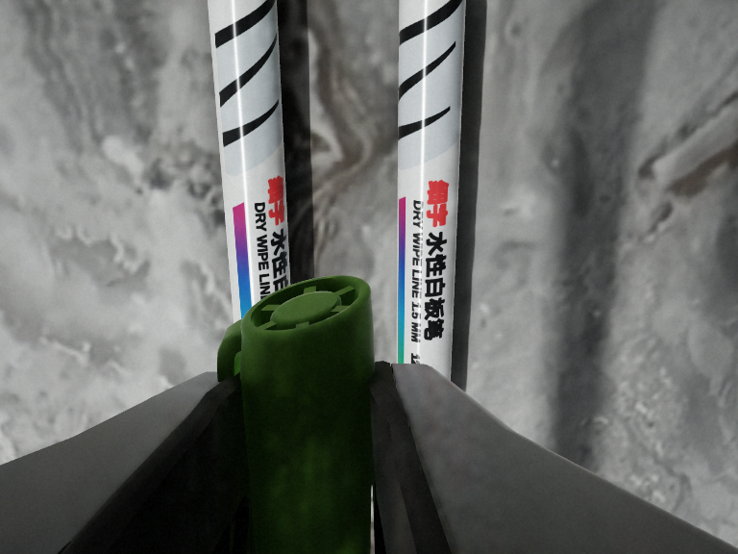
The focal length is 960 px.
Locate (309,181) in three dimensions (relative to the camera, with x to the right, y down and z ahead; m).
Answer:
(-0.010, -0.016, 0.162)

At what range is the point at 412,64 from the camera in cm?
14.5

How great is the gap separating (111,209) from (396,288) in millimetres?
52

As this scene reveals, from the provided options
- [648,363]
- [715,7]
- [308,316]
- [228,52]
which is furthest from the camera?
[648,363]

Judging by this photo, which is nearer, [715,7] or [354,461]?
[354,461]

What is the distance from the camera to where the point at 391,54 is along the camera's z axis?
15.4cm

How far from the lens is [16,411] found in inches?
6.80

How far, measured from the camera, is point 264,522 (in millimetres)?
90

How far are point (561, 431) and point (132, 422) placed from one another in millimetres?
141

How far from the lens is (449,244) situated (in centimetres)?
16.1

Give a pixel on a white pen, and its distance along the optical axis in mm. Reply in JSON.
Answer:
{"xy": [425, 120], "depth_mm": 149}

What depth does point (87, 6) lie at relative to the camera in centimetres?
14.2

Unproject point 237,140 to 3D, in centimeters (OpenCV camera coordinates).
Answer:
(-2.0, -2.1, 14.5)

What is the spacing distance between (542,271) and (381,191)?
0.116 ft

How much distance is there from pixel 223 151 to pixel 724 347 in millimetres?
110

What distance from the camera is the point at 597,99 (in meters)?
0.164

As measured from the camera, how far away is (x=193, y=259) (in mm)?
165

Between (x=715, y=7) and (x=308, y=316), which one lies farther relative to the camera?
(x=715, y=7)
